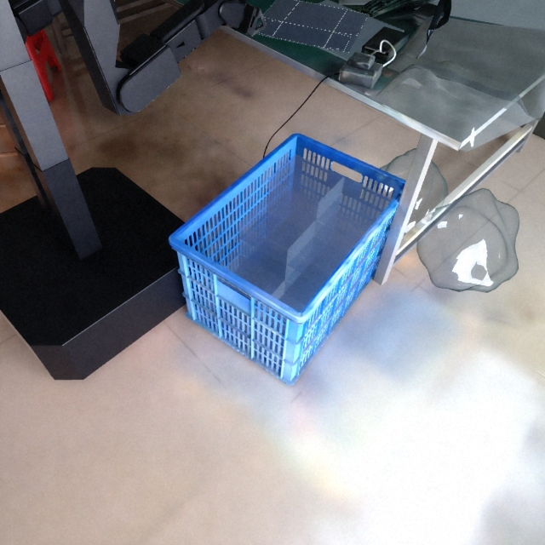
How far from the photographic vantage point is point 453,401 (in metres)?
1.477

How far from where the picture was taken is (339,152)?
1.612 meters

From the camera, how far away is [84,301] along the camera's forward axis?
137.2cm

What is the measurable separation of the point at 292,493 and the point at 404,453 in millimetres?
349

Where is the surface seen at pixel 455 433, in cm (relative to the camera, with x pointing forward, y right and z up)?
(141.2, 55.2, -48.8)

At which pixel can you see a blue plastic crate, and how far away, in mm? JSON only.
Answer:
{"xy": [225, 320], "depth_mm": 1486}

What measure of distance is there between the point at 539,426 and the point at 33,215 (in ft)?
5.806

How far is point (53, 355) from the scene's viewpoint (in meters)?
1.319

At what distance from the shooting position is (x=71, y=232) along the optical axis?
137.8cm

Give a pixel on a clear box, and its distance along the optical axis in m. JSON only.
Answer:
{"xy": [280, 267], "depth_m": 1.616}

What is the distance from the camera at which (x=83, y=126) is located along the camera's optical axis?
7.617ft

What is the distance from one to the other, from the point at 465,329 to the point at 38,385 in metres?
1.432

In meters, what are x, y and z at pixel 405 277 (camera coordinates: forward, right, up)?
(1.788, 0.510, -0.018)

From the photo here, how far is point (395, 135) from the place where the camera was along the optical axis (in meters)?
2.365

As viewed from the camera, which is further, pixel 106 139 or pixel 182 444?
pixel 106 139

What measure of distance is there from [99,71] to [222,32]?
91.73 inches

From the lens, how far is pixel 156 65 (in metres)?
1.024

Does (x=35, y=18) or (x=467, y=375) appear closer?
(x=35, y=18)

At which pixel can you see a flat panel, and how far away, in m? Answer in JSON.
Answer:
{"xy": [306, 20], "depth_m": 1.437}

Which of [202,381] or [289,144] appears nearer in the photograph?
[202,381]
